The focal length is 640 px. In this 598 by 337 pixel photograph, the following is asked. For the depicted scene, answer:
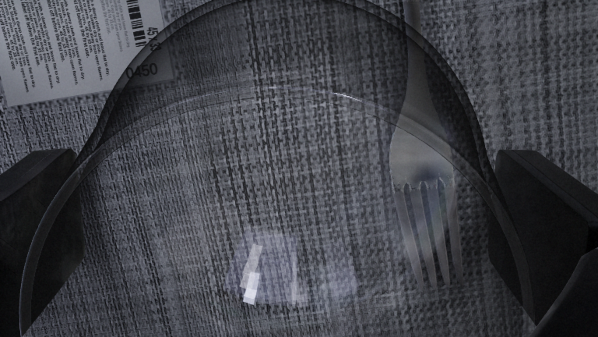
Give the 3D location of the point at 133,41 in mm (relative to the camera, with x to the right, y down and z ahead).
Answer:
(-58, -45, 226)

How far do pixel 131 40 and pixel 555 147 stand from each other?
0.158m

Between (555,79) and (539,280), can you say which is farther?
(555,79)

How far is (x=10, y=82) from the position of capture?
231 millimetres

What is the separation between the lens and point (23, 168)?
10.4 centimetres

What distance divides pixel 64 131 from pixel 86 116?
0.010 meters

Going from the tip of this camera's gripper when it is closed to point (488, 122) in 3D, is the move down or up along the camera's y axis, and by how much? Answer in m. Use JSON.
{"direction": "up", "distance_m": 0.020}

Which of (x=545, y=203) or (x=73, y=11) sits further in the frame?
(x=73, y=11)

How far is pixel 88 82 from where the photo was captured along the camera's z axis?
0.230 metres

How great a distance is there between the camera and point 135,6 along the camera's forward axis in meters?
0.222

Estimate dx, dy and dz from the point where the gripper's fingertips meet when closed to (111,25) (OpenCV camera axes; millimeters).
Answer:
(-63, -54, 96)

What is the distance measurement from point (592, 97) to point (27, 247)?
0.201 meters

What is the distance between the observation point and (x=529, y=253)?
9.9 centimetres

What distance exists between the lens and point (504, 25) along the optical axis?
0.729 feet

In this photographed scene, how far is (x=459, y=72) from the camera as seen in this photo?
227 millimetres

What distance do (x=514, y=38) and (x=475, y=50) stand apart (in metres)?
0.014

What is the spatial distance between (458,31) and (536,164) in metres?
0.130

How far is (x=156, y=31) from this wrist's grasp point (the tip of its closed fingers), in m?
0.119

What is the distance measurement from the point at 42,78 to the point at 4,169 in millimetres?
39

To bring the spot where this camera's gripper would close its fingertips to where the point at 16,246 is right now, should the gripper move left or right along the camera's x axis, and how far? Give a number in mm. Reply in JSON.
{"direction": "left", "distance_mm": 38}

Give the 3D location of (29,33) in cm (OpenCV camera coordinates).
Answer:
(-9.6, -4.8, 22.6)

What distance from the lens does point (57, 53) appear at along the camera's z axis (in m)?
0.228

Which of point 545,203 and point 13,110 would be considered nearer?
point 545,203

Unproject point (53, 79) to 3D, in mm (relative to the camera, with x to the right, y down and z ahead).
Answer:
(-89, -32, 230)

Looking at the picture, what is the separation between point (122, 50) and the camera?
227 millimetres
